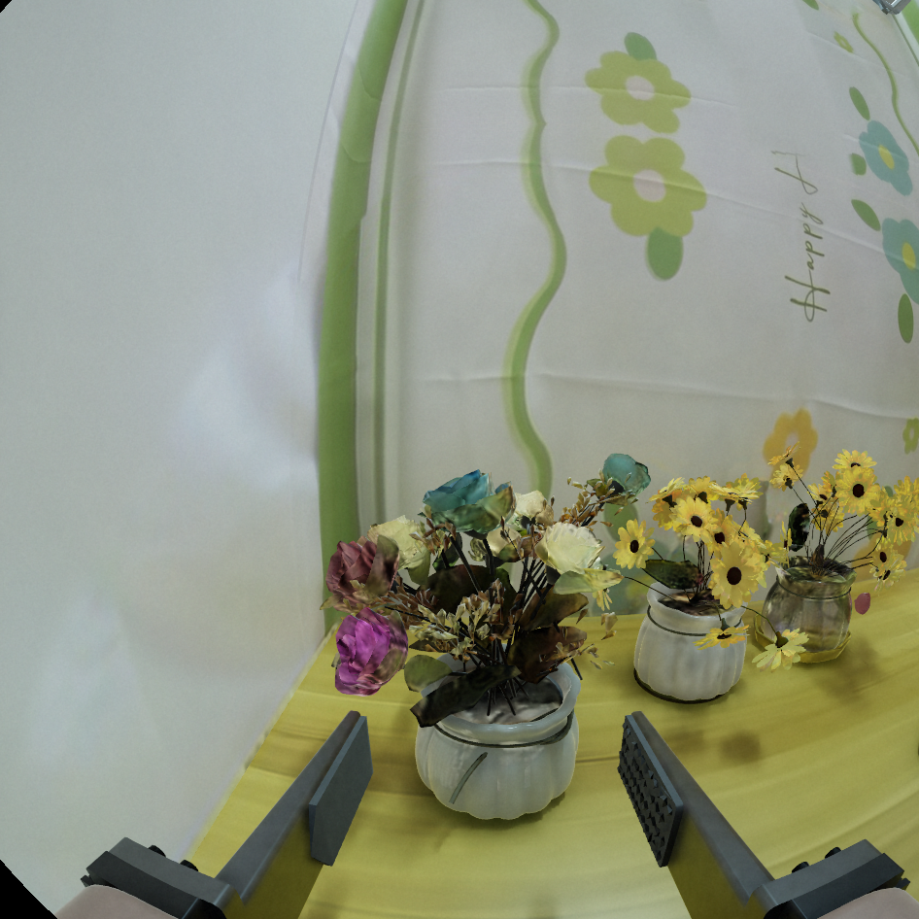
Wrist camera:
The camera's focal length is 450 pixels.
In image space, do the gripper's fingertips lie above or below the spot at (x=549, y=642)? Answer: Below
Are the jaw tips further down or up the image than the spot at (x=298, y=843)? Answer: Up
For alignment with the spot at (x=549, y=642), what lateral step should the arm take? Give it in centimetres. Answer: Right 2.6 centimetres
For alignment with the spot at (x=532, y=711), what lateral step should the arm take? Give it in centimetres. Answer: Right 1.8 centimetres
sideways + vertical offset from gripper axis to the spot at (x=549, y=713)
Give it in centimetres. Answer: Right 2.6 centimetres, then down 2.5 centimetres
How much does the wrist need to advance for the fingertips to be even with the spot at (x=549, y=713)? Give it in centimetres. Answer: 6.9 centimetres
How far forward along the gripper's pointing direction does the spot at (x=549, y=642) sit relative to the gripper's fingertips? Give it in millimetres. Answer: 85 millimetres
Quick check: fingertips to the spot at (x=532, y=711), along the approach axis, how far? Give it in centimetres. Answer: 7.6 centimetres
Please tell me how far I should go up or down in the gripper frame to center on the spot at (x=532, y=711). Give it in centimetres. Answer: Down 2.8 centimetres
